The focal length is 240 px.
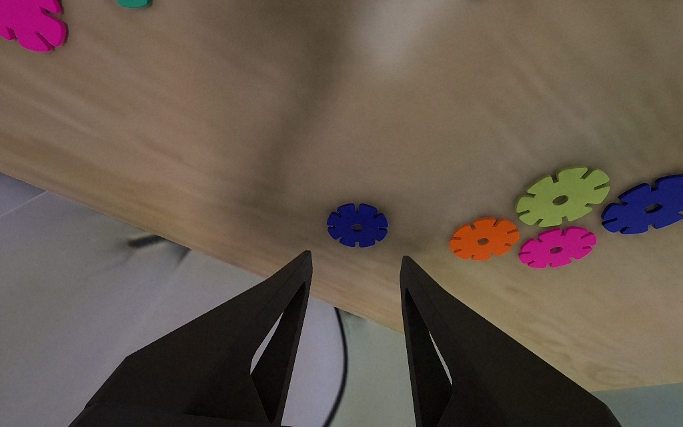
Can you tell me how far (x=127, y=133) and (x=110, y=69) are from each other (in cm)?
2.7

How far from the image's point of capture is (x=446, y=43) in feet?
0.239

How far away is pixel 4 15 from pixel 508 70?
162 mm

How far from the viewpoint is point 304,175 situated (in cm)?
11.1

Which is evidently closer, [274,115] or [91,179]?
[274,115]

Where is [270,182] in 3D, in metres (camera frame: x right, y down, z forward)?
(-0.034, -0.015, 0.116)

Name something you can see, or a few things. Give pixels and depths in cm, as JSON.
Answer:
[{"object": "yellow-green snowflake block", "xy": [565, 181], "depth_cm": 9.8}, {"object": "pink snowflake block", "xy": [579, 237], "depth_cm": 11.8}, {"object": "blue snowflake block", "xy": [354, 217], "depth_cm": 12.3}, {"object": "orange snowflake block", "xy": [501, 231], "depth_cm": 12.0}]

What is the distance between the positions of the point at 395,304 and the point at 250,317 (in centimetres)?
15.0

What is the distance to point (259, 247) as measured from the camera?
0.153 m

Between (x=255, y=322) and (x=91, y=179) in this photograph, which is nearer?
(x=255, y=322)

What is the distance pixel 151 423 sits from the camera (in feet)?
0.122

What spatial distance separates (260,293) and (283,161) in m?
0.059

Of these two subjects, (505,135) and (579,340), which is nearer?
(505,135)

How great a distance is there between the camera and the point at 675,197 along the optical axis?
98mm

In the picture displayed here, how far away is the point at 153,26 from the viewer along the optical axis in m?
0.077

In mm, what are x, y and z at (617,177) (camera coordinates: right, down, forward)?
(112, -15, 97)

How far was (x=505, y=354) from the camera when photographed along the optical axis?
5.0cm

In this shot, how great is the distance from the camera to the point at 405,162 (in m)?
0.102
